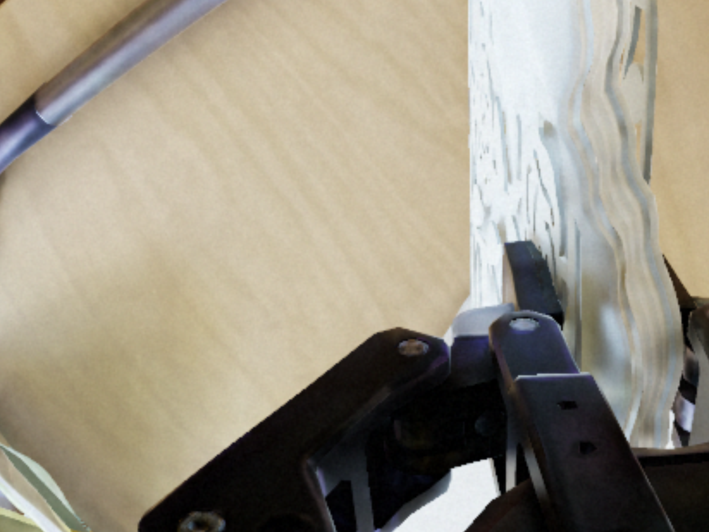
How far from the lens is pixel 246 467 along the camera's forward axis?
95 millimetres

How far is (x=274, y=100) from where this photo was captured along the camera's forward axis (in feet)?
1.10

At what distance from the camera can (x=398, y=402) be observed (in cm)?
11.2

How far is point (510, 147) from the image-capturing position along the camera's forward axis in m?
0.19

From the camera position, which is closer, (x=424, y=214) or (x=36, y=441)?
(x=424, y=214)

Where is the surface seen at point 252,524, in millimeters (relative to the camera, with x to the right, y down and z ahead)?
(-12, 29, 85)

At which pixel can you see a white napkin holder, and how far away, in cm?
(491, 155), 21.5 cm

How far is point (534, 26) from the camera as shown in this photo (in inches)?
4.44

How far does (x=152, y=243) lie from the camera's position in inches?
14.57

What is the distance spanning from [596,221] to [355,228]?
0.25 m

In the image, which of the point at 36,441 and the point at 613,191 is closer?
the point at 613,191

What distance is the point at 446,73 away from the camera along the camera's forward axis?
1.069 ft

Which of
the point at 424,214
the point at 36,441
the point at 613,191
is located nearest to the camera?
the point at 613,191

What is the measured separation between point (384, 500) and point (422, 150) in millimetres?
238

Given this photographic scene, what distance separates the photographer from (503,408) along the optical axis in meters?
0.12

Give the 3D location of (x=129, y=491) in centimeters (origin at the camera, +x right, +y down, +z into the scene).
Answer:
(-13.4, 13.2, 43.9)

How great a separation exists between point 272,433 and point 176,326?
29.7 centimetres

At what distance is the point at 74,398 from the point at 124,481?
0.196 ft
